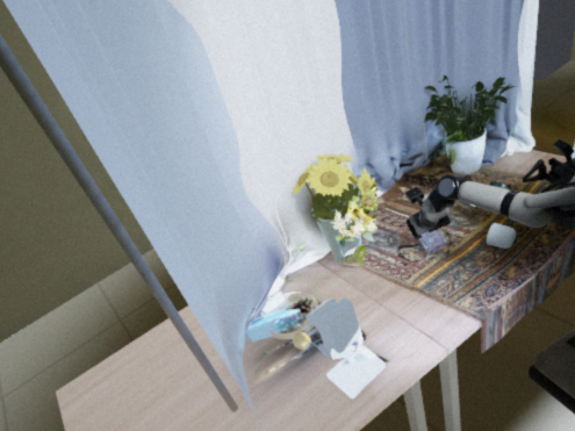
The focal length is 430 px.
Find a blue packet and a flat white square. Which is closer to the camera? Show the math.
Blue packet: at (261, 330), depth: about 132.9 cm
Flat white square: at (357, 359), depth: about 118.6 cm
Depths: 118.6 < 132.9
Closer to the camera: flat white square
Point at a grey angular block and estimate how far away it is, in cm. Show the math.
Pixel: (331, 315)
Edge pixels: (323, 302), (344, 350)
Size in pixels = sqrt((344 - 323)^2 + (350 - 302)^2) = 52 px
True size: about 14.6 cm
Distance = focal length * true size / size in pixels = 430 * 14.6 / 52 = 120.7 cm
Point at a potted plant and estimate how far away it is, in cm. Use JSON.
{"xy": [471, 155], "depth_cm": 164.0}
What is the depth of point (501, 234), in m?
1.326
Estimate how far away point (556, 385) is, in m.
1.635
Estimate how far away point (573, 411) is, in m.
1.590
